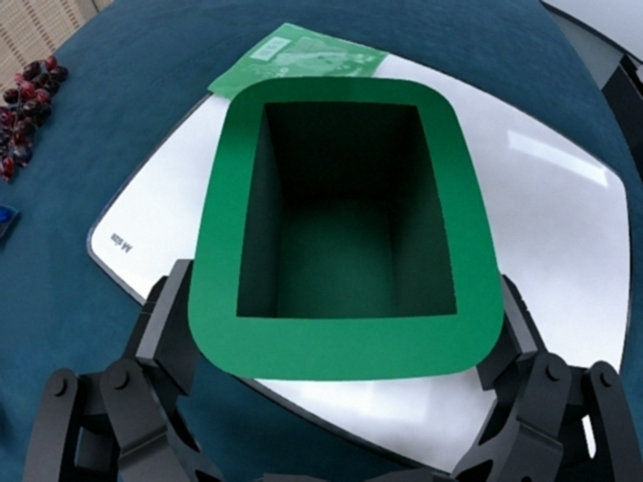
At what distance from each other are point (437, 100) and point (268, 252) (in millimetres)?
71

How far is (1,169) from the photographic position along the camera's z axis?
14.7 centimetres

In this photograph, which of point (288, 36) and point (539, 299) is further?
point (288, 36)

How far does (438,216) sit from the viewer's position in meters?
0.07

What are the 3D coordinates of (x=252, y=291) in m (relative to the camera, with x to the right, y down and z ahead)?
(-0.017, 0.012, 0.073)

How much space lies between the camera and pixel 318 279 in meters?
0.12

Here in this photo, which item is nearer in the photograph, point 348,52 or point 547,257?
point 547,257

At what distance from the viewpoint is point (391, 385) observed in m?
0.11

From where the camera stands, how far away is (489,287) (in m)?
0.06

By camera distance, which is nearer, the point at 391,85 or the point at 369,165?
the point at 391,85

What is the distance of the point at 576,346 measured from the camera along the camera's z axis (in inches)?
4.23

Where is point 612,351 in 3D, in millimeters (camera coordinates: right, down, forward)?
(155, 59, 104)

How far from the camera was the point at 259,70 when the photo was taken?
171 mm

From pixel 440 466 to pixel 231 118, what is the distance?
0.469ft

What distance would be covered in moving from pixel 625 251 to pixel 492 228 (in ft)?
0.36

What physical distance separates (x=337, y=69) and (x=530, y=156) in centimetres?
13.2

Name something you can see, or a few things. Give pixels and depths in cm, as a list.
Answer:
- dark red grapes (13, 126): 15.9 cm
- green tub (304, 267): 12.0 cm

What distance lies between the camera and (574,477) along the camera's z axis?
1.66 inches
